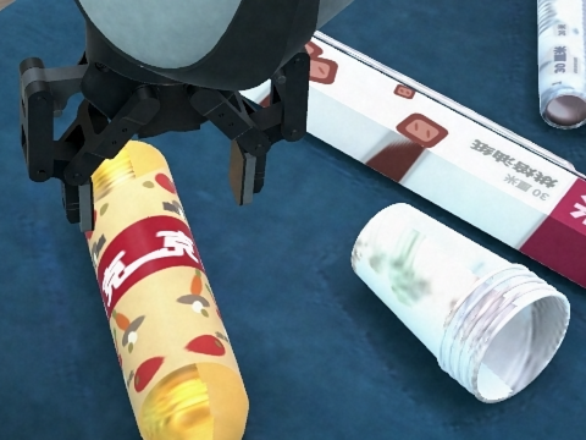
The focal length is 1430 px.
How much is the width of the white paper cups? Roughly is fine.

6cm.

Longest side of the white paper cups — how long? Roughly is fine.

13cm.

